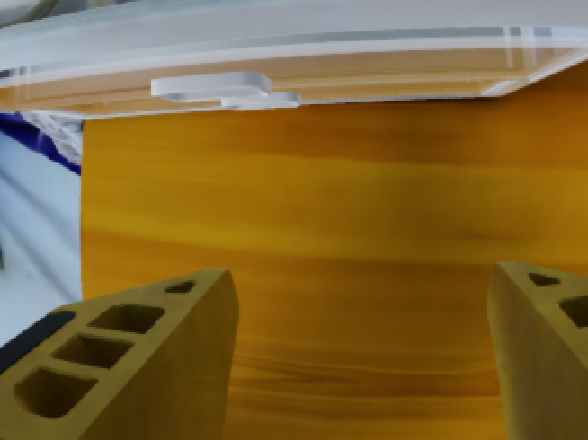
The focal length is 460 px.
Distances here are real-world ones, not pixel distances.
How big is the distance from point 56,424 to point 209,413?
0.042m

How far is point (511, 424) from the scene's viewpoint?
0.079 meters

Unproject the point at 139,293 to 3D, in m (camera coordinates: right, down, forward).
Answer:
(-0.029, 0.015, 0.085)

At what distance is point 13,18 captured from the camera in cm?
10.1

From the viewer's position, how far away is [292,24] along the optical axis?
0.277 ft

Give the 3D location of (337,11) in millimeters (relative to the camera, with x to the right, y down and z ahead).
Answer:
(7, -37, 77)

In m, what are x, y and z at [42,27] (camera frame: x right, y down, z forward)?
(-0.051, -0.035, 0.076)

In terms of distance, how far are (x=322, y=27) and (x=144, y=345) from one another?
0.068 m

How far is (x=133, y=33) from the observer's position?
0.084m

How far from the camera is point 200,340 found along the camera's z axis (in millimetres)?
82

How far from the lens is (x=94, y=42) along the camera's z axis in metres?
0.088

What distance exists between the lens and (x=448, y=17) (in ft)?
0.262

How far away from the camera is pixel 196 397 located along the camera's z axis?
80 mm

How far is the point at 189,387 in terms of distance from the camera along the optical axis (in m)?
0.077
